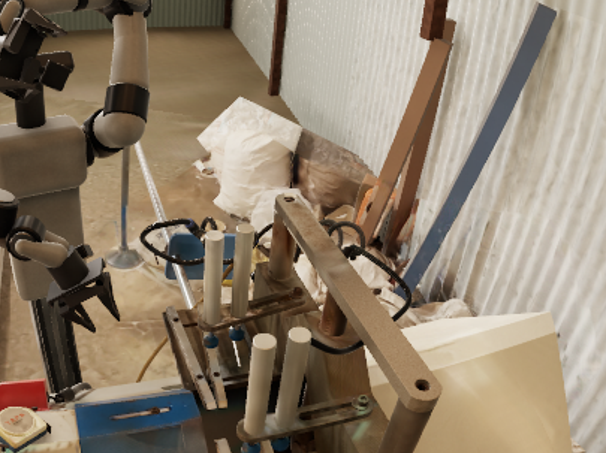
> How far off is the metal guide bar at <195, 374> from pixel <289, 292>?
My estimate is 21.1 centimeters.
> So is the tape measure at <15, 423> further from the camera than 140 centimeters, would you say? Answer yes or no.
No.
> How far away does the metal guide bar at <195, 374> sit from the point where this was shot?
Approximately 90.8 centimeters.
